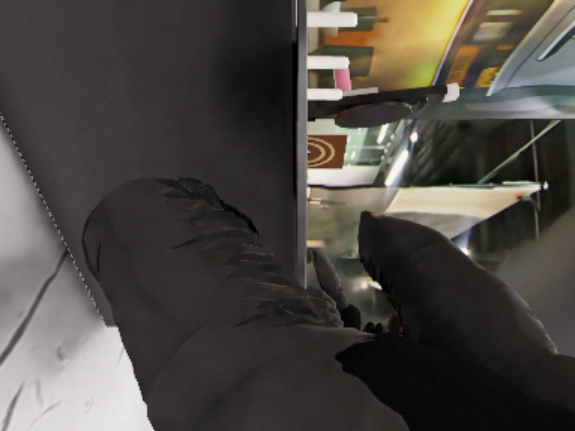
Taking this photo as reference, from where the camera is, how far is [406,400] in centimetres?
5.0

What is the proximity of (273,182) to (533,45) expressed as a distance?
4.703ft

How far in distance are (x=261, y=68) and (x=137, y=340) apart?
78 mm

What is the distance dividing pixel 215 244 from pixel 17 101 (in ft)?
0.296

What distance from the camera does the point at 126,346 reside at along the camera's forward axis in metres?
0.075

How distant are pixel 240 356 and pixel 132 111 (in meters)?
0.098

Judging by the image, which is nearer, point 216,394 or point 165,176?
point 216,394

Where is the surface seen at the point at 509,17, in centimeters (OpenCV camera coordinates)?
(52.3, -46.7, 123.4)

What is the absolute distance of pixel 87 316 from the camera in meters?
0.205

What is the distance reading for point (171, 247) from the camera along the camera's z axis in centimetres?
7.5

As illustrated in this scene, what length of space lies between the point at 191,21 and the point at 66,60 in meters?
0.032

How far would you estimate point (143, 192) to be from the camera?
0.281ft

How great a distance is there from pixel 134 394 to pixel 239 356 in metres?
0.230

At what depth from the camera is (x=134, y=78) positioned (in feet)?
0.427

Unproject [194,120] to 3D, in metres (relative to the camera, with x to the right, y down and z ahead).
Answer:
(-0.024, -0.025, 0.139)

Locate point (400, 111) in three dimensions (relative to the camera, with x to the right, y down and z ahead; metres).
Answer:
(0.150, -0.138, 0.706)

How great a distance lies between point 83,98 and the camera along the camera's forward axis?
0.442 ft

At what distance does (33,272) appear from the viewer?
16.3 centimetres

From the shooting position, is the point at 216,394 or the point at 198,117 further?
the point at 198,117

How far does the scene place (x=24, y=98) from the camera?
13.5 centimetres
